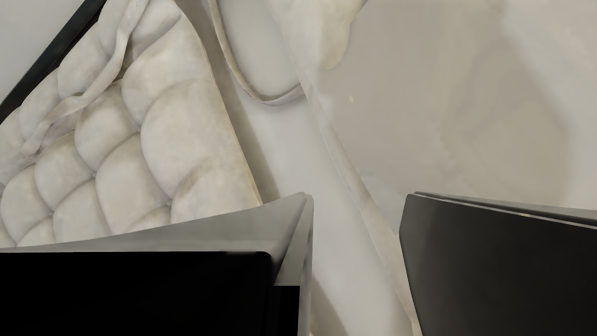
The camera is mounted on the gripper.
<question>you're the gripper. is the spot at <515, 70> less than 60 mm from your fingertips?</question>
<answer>no</answer>
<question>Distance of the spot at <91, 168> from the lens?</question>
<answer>The spot at <91, 168> lies at roughly 396 mm from the camera.</answer>
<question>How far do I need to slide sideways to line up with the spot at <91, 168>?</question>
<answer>The side offset from the fingertips to the spot at <91, 168> works out to 189 mm left.</answer>
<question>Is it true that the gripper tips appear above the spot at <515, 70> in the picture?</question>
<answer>No.</answer>
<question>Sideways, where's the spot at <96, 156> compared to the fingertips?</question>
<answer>Taken left-right from the claw, the spot at <96, 156> is located 178 mm left.</answer>
